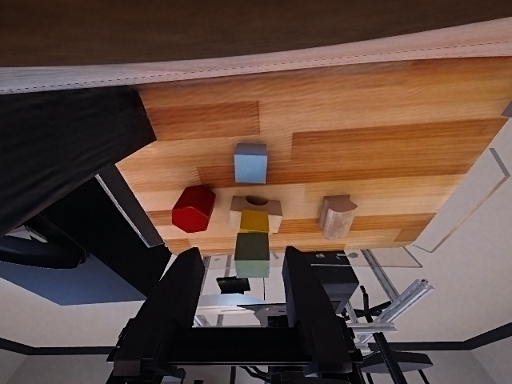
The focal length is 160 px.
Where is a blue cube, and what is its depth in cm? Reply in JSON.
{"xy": [246, 173], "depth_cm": 15.1}
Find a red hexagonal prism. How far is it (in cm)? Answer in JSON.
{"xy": [184, 217], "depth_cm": 16.9}
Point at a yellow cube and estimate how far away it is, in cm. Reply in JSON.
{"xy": [250, 224], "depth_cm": 16.1}
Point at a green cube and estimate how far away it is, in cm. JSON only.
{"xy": [258, 250], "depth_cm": 14.1}
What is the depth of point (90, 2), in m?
0.015
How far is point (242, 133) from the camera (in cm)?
15.9
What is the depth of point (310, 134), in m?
0.160
